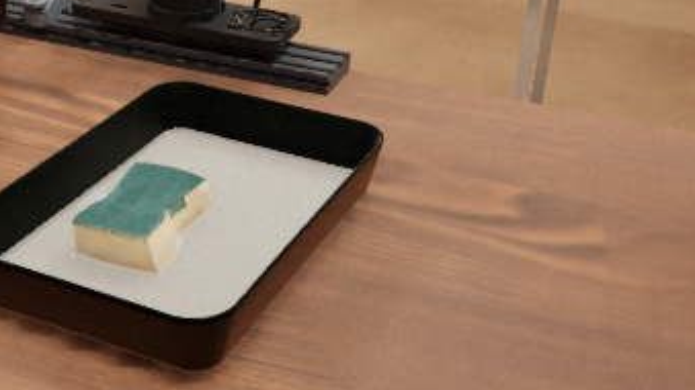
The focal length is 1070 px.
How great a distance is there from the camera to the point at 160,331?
56.3cm

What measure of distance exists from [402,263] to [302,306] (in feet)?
0.271

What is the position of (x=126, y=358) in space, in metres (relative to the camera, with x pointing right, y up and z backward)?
(-0.123, -0.091, -0.588)

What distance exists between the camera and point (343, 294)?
656 mm

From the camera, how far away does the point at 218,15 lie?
3.092 ft

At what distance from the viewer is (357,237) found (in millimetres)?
715

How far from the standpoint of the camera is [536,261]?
2.308ft

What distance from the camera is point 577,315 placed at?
2.146 feet

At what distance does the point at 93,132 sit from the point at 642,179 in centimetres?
40.6

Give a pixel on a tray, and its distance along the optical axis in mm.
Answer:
[267,237], 695 mm

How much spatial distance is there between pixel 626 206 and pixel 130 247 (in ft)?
1.171

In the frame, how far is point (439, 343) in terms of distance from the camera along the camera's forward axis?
62.0 cm

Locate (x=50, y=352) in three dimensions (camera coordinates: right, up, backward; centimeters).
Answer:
(-16.6, -8.7, -58.8)

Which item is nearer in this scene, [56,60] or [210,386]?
[210,386]

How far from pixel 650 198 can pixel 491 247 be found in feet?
0.487

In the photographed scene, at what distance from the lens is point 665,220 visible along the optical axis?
0.761m
